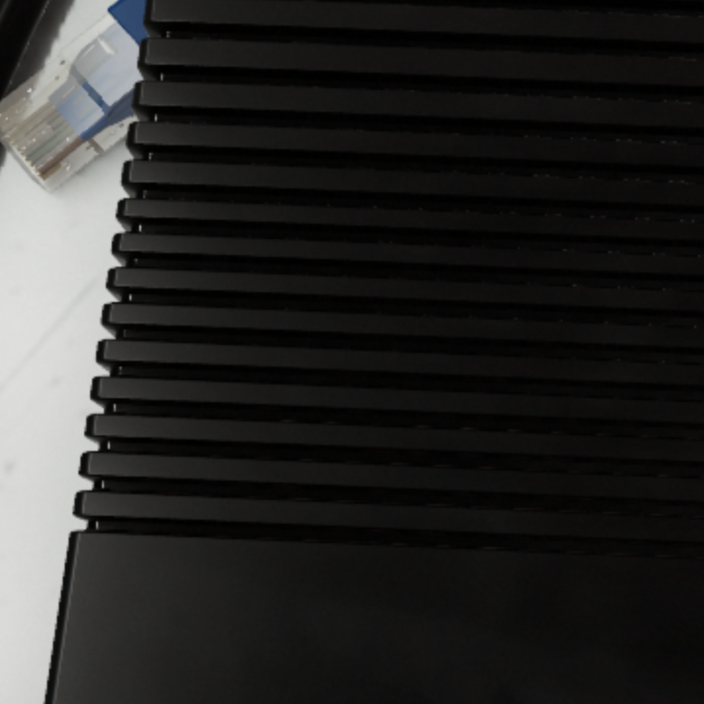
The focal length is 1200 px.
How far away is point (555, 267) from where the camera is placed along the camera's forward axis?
0.098 meters

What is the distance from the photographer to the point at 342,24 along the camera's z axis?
10.5 cm

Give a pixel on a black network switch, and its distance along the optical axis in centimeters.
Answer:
[452, 632], 9.3 centimeters

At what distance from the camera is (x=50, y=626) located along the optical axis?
151mm

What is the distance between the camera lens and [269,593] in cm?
9.5

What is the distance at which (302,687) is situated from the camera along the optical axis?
9.4 cm

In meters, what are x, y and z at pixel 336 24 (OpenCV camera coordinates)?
(-0.001, -0.029, 0.105)

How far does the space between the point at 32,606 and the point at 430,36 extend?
87 millimetres

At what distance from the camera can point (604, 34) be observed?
10.2 centimetres

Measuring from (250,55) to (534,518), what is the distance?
0.047 m

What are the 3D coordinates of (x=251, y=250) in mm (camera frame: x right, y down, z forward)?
(-8, -9, 101)

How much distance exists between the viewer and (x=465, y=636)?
0.306 ft

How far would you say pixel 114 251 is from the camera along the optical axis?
103mm

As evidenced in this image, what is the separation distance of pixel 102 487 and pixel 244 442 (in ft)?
0.038

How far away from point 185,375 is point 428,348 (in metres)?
0.020
